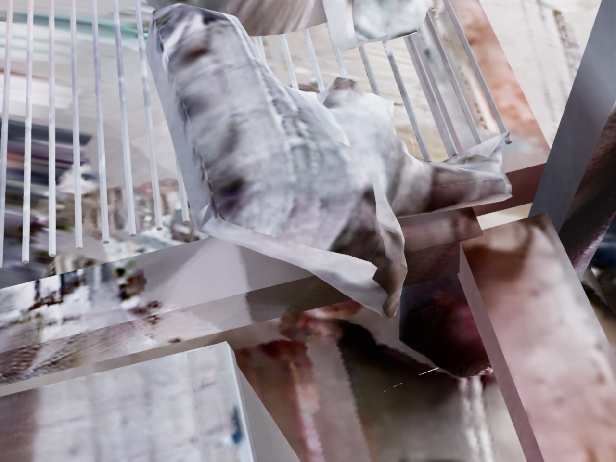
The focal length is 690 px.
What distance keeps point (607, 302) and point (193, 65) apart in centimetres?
42.7

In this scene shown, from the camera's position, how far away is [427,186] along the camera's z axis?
1.042 feet

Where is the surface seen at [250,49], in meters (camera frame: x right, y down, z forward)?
(-0.023, -0.075, 0.283)

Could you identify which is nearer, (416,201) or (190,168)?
(190,168)

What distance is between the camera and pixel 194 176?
10.67 inches

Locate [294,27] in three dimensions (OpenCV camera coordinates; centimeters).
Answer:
(-0.8, -12.2, 41.3)

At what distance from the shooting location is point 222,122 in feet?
0.855

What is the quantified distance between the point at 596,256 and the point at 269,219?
1.353 feet

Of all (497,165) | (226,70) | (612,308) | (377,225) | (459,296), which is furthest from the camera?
(612,308)

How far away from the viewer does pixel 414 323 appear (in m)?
0.526

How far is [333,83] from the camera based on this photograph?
0.339 m

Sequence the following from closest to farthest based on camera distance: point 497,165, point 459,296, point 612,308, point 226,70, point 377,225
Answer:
point 377,225 → point 226,70 → point 497,165 → point 459,296 → point 612,308

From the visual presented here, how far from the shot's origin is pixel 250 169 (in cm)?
24.3

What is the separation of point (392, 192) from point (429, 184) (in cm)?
2.4

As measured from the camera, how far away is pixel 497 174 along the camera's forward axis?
33.3 centimetres

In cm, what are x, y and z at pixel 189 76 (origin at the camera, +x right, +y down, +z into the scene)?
(-4.9, -6.4, 28.4)

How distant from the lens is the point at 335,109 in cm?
31.9

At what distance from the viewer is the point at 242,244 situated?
10.87 inches

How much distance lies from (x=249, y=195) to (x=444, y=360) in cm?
33.9

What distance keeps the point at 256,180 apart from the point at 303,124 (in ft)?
0.105

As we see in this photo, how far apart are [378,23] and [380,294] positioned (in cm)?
16.7

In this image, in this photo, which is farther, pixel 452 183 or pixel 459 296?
pixel 459 296

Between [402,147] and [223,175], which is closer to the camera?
[223,175]
